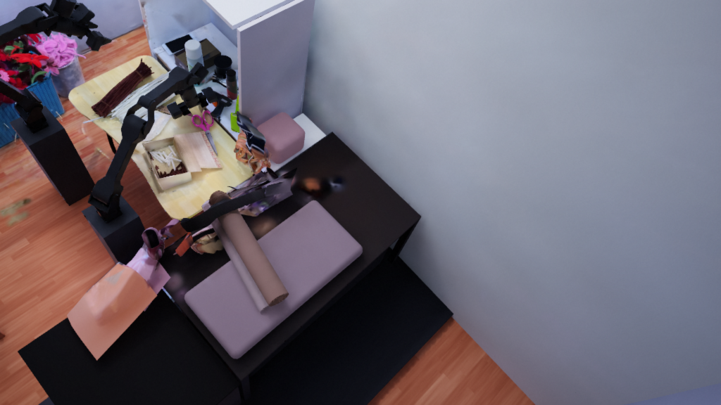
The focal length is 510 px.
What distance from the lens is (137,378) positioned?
1.628 meters

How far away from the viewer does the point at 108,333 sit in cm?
162.8

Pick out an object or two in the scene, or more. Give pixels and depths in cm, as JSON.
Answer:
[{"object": "pink paper sheet", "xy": [146, 264], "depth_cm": 172.2}, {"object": "small cardboard box", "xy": [189, 149], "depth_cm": 197.3}, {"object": "orange paper sheet", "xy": [101, 330], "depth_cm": 163.6}, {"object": "brown paper roll", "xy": [263, 271], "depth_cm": 163.3}]

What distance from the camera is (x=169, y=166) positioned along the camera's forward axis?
196.0 centimetres

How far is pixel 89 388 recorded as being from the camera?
5.221 ft

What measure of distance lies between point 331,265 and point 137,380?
2.377 ft

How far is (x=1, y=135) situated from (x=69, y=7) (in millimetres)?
1011

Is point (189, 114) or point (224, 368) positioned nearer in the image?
point (224, 368)

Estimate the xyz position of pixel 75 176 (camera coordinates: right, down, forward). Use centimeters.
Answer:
(-124.1, -11.5, 220.3)

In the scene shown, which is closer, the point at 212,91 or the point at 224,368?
the point at 224,368

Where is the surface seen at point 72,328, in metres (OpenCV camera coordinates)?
(-0.951, 0.417, 1.668)

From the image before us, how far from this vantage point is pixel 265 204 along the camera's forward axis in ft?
6.197

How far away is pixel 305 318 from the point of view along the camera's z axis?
1.751m

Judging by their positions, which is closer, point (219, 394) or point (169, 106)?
point (219, 394)

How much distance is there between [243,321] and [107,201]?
62.1cm

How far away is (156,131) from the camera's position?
201.8 centimetres

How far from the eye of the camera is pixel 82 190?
2.304 meters

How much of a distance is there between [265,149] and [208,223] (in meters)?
0.407
